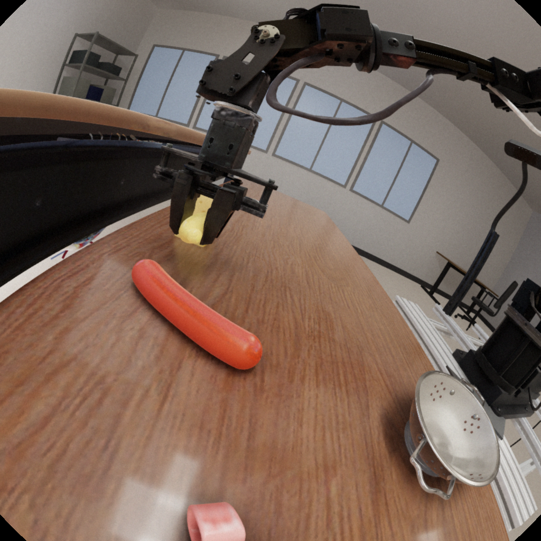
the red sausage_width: 2.3 centimeters
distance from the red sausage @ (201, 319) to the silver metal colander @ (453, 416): 22.1 centimeters
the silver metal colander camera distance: 15.0 centimeters
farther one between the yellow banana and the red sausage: the yellow banana
